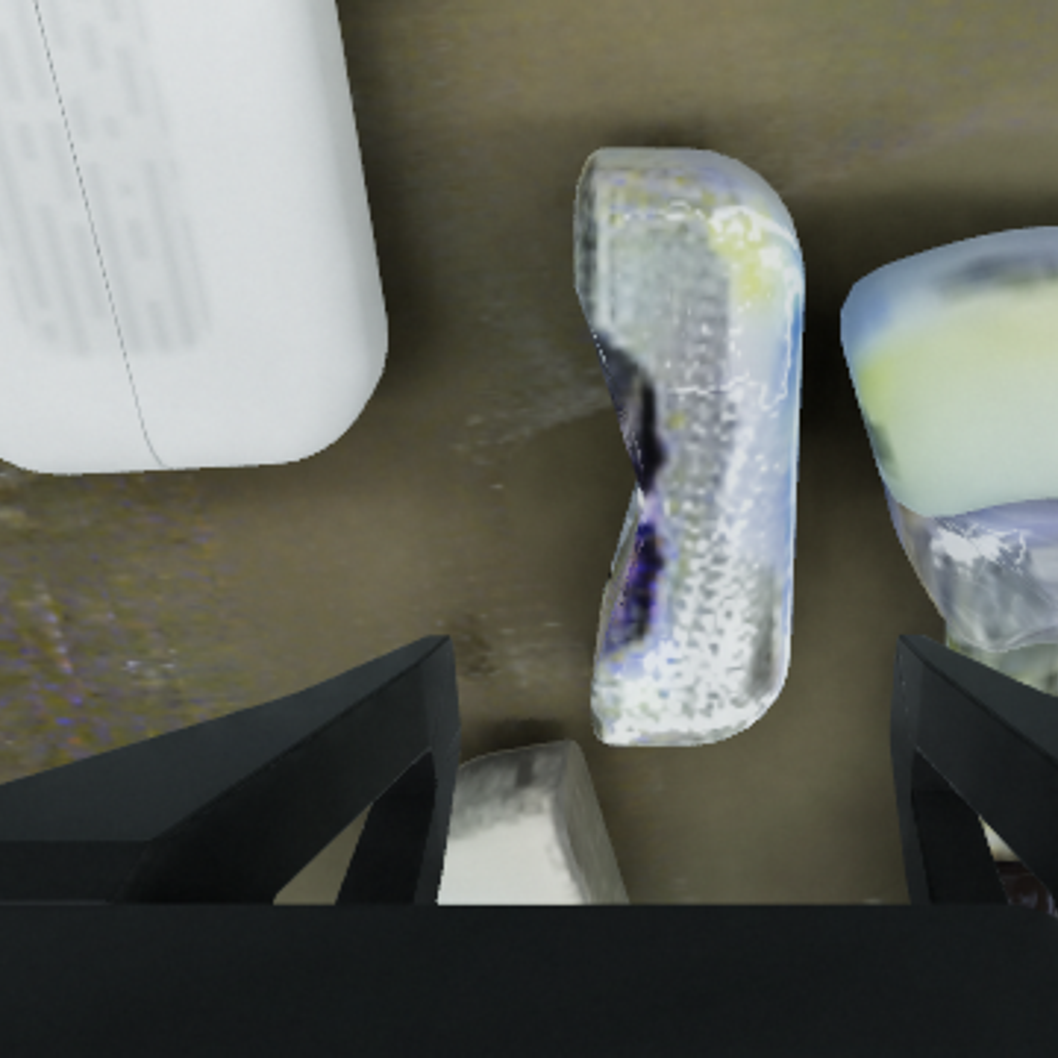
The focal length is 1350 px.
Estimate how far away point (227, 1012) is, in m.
0.066
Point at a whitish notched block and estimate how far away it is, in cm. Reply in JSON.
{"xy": [683, 271], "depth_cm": 17.4}
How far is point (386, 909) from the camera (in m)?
0.070
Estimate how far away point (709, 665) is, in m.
0.201
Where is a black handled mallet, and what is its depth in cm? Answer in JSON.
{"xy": [985, 348], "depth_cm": 17.5}
